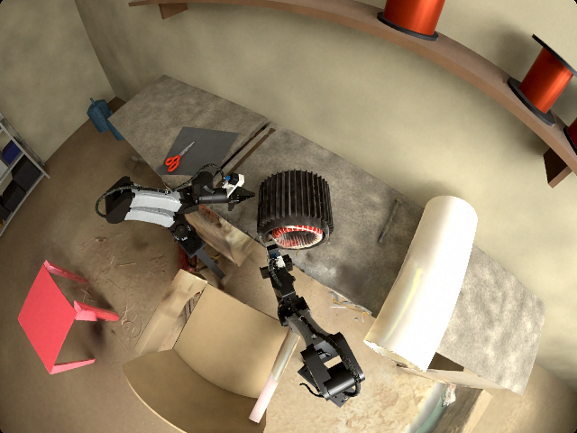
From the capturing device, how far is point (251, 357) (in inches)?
39.55

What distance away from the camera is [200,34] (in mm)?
1017

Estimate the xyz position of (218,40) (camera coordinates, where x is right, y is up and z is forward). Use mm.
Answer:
(-353, 892, 995)

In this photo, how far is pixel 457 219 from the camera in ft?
2.457

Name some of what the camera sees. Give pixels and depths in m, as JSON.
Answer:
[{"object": "red stool", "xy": [41, 321], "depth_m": 0.912}, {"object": "beige chair", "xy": [237, 357], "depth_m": 1.001}, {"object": "cream sheet roll", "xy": [433, 244], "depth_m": 0.737}, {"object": "motor stator", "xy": [291, 226], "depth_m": 0.752}, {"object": "long flat brown strip", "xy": [249, 153], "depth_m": 1.153}, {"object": "dark grey sheet", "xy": [210, 148], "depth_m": 1.154}]

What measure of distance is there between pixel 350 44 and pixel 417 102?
30.8 cm

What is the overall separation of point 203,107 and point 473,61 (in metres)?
1.352

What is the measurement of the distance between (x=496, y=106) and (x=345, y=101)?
58.0cm

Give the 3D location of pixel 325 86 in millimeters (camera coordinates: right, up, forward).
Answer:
(152, 531, 904)

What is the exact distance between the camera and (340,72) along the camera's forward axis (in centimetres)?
81.3

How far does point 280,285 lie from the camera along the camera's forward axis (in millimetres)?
616

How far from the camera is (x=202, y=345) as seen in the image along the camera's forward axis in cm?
101.8

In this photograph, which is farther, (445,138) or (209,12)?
(209,12)

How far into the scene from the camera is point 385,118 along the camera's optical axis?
2.801 feet

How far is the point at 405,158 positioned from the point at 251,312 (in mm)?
977

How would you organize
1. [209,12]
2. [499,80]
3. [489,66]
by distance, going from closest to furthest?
[499,80]
[489,66]
[209,12]

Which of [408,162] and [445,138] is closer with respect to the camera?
[445,138]

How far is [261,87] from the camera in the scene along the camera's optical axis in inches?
44.12
